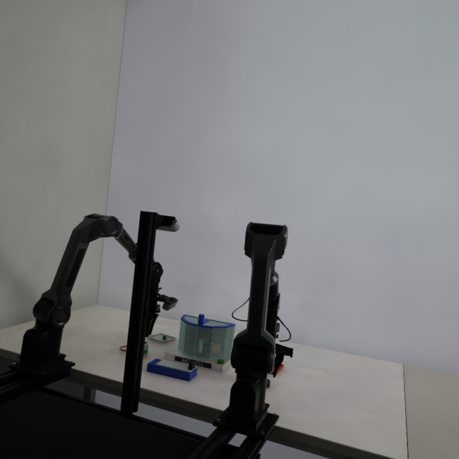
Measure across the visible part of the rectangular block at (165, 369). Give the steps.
Actual size ≈ 15.1 cm
Edges: (147, 369), (197, 370)
Size in pixels = √((197 − 147)² + (370 − 369)²) = 50 px
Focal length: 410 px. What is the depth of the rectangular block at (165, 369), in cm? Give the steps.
Distance from the camera = focal length × actual size ÷ size in pixels = 410 × 15.1 ÷ 50 = 123.8 cm
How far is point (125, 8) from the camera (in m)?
1.926
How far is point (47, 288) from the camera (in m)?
1.656
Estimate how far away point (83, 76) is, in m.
1.716
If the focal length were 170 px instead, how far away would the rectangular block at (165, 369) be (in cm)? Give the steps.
Distance from the camera = focal length × actual size ÷ size in pixels = 170 × 15.1 ÷ 50 = 51.3 cm
